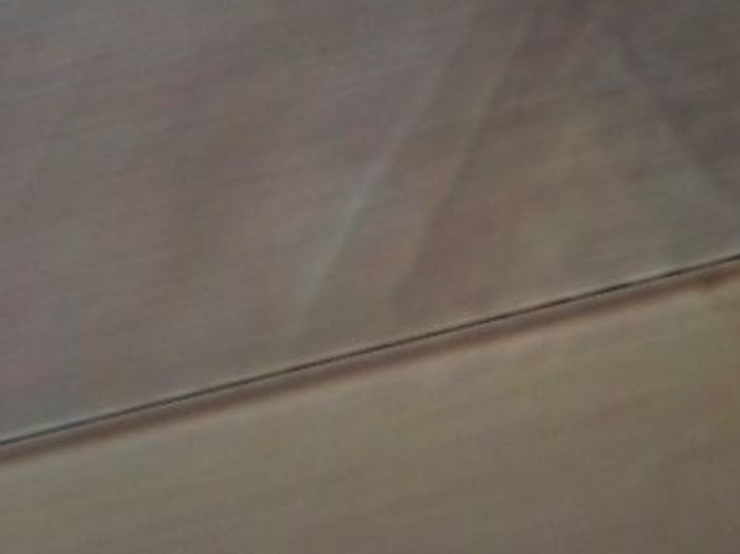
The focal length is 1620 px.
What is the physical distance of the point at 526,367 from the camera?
0.17 meters

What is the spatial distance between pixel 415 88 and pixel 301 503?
67mm

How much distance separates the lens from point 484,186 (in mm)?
192

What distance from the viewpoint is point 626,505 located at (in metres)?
0.15

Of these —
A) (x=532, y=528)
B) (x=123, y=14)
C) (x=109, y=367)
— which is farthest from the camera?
(x=123, y=14)

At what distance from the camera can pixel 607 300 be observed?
0.17m

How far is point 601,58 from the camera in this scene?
0.678 ft

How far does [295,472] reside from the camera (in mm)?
163

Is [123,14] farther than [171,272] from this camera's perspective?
Yes

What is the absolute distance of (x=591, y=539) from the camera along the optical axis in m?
0.15

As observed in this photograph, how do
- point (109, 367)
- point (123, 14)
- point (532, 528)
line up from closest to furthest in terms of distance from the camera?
point (532, 528) → point (109, 367) → point (123, 14)

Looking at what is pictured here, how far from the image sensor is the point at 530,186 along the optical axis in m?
0.19

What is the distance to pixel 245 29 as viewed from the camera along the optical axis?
22.3 centimetres

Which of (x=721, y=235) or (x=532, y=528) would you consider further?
(x=721, y=235)

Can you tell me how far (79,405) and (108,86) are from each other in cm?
5.8

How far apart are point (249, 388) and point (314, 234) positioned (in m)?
0.03

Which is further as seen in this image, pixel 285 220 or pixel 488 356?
pixel 285 220

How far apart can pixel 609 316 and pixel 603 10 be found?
0.06 m

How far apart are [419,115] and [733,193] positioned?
0.04 meters

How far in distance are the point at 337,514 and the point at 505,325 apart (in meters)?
0.03

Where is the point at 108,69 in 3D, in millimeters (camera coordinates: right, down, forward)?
(-35, -28, 221)

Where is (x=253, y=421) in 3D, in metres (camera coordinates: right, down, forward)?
(-0.012, 0.015, 0.169)

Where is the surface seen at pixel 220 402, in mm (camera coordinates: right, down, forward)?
(-16, 13, 172)
